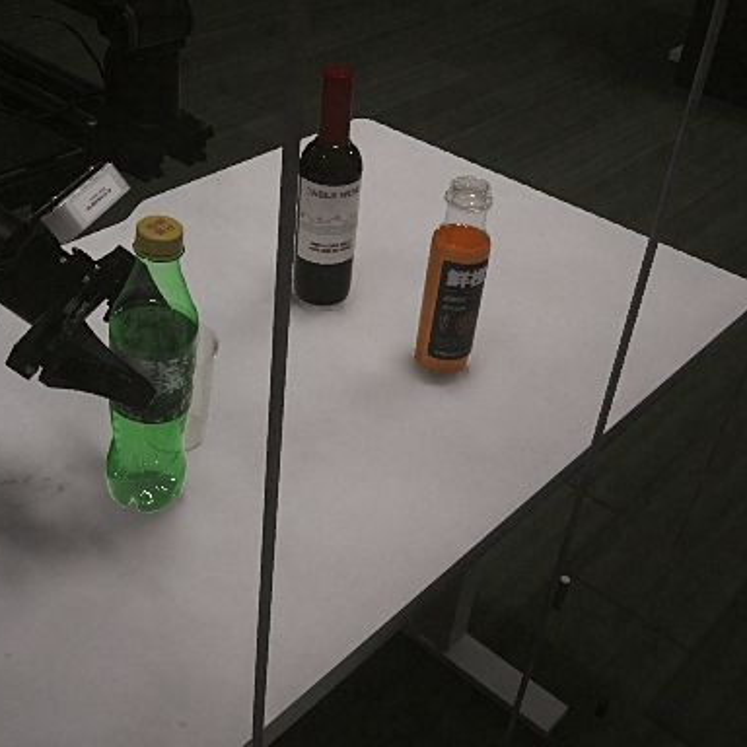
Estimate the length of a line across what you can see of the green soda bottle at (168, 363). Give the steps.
Actual size ≈ 5.1 cm
Endpoints: (124, 363), (196, 364)
Size in the image = √((196 − 124)² + (364 − 363)²) = 72 px
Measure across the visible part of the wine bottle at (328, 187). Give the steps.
Actual size ≈ 23.8 cm
Endpoints: (317, 304), (341, 66)
Size in the image = √((341 − 317)² + (304 − 66)²) = 239 px
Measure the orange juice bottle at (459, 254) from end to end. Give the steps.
Actual size ≈ 18.6 cm
Endpoints: (440, 373), (472, 175)
Size in the image = √((472 − 440)² + (373 − 175)²) = 201 px
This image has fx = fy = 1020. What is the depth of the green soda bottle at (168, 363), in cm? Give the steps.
Depth = focal length × actual size / size in the image = 1020 × 5.1 / 72 = 72.2 cm
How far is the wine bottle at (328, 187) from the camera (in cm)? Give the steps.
Depth = focal length × actual size / size in the image = 1020 × 23.8 / 239 = 101.6 cm
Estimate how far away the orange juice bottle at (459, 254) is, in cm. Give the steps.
Depth = focal length × actual size / size in the image = 1020 × 18.6 / 201 = 94.4 cm
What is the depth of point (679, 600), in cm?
174.7
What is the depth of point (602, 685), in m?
1.596
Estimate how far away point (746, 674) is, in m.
1.631
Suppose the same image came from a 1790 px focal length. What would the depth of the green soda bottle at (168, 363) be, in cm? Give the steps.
Depth = focal length × actual size / size in the image = 1790 × 5.1 / 72 = 126.8 cm
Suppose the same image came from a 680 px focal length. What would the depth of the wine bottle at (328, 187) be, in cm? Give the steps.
Depth = focal length × actual size / size in the image = 680 × 23.8 / 239 = 67.7 cm
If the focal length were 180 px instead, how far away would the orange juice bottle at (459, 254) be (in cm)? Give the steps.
Depth = focal length × actual size / size in the image = 180 × 18.6 / 201 = 16.7 cm
